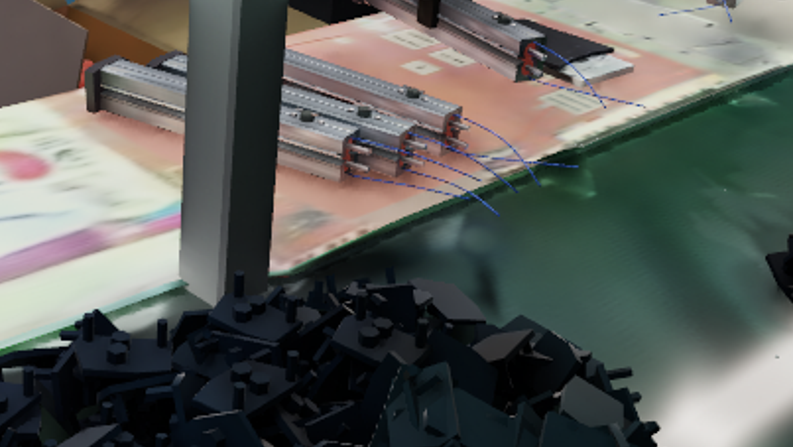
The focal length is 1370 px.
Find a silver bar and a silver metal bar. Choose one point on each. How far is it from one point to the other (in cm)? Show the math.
Silver bar: pixel (121, 79), depth ≈ 111.2 cm
Silver metal bar: pixel (481, 38), depth ≈ 114.9 cm
Gap across the image ≈ 29.8 cm
Depth gap = 114.9 - 111.2 = 3.7 cm
Straight-line distance = √(gap across the image² + depth gap²) = √(29.8² + 3.7²) = 30.0 cm
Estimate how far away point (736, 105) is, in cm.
127.9
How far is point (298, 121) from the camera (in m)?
1.050
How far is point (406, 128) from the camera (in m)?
1.052
